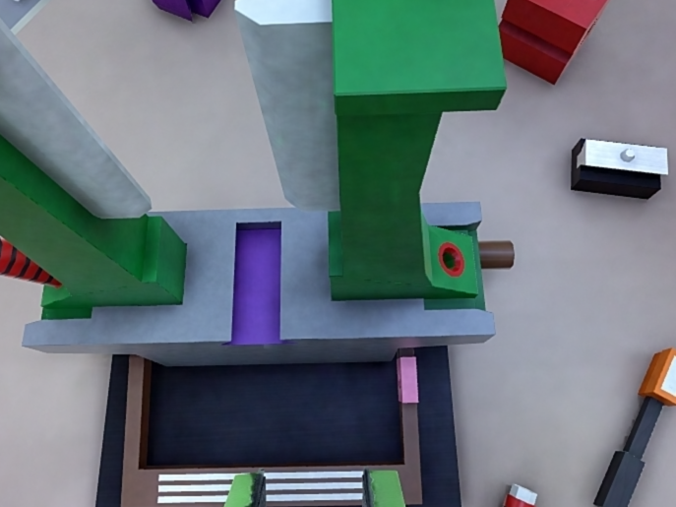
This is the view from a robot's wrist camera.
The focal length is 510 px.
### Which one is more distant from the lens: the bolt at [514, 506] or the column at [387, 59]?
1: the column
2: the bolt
2

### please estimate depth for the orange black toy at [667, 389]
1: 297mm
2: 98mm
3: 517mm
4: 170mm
1

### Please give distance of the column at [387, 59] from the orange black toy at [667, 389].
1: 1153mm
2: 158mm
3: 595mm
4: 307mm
4

